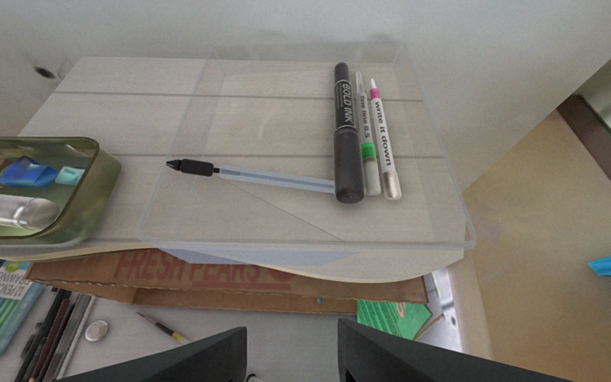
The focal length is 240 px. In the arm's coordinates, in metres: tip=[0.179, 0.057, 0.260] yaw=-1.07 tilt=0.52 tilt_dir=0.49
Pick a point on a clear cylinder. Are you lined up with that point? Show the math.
Clear cylinder: pixel (29, 217)
Going straight down, the gripper lands at: (300, 337)
Gap right in the picture ≈ -0.132 m
Gap up in the picture ≈ 0.053 m
Picture right, in the arm's axes = (cos(yaw), sin(yaw)) = (cos(-1.07), sin(-1.07)) = (0.480, -0.877)
Picture up, in the arm's axes = (-sin(yaw), cos(yaw)) = (0.877, 0.480)
Move = gap right × picture right + gap up × picture up = -0.132 × (0.480, -0.877) + 0.053 × (0.877, 0.480) = (-0.017, 0.141) m
Goal = tip + move = (0.179, 0.057) + (-0.017, 0.141) = (0.162, 0.198) m
Distance to move = √((-0.017)² + 0.141²) = 0.142 m
Lined up (within 0.02 m)? 0.142 ≥ 0.02, so no
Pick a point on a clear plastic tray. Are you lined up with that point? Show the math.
Clear plastic tray: pixel (175, 202)
Going straight down, the gripper lands at: (300, 337)
Gap right in the picture ≈ -0.076 m
Gap up in the picture ≈ 0.074 m
Picture right, in the arm's axes = (cos(yaw), sin(yaw)) = (cos(-1.07), sin(-1.07)) = (0.480, -0.877)
Picture up, in the arm's axes = (-sin(yaw), cos(yaw)) = (0.877, 0.480)
Move = gap right × picture right + gap up × picture up = -0.076 × (0.480, -0.877) + 0.074 × (0.877, 0.480) = (0.028, 0.102) m
Goal = tip + move = (0.179, 0.057) + (0.028, 0.102) = (0.207, 0.159) m
Distance to move = √(0.028² + 0.102²) = 0.106 m
Lined up (within 0.02 m)? 0.106 ≥ 0.02, so no
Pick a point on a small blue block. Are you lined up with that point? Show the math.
Small blue block: pixel (36, 172)
Going straight down, the gripper lands at: (300, 337)
Gap right in the picture ≈ -0.172 m
Gap up in the picture ≈ 0.094 m
Picture right, in the arm's axes = (cos(yaw), sin(yaw)) = (cos(-1.07), sin(-1.07)) = (0.480, -0.877)
Picture up, in the arm's axes = (-sin(yaw), cos(yaw)) = (0.877, 0.480)
Move = gap right × picture right + gap up × picture up = -0.172 × (0.480, -0.877) + 0.094 × (0.877, 0.480) = (0.000, 0.196) m
Goal = tip + move = (0.179, 0.057) + (0.000, 0.196) = (0.179, 0.253) m
Distance to move = √(0.000² + 0.196²) = 0.196 m
Lined up (within 0.02 m)? 0.196 ≥ 0.02, so no
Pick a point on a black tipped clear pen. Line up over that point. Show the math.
Black tipped clear pen: pixel (206, 171)
Going straight down, the gripper lands at: (300, 337)
Gap right in the picture ≈ -0.052 m
Gap up in the picture ≈ 0.083 m
Picture right, in the arm's axes = (cos(yaw), sin(yaw)) = (cos(-1.07), sin(-1.07)) = (0.480, -0.877)
Picture up, in the arm's axes = (-sin(yaw), cos(yaw)) = (0.877, 0.480)
Move = gap right × picture right + gap up × picture up = -0.052 × (0.480, -0.877) + 0.083 × (0.877, 0.480) = (0.048, 0.085) m
Goal = tip + move = (0.179, 0.057) + (0.048, 0.085) = (0.227, 0.142) m
Distance to move = √(0.048² + 0.085²) = 0.098 m
Lined up before the move (within 0.02 m)? 0.098 ≥ 0.02, so no
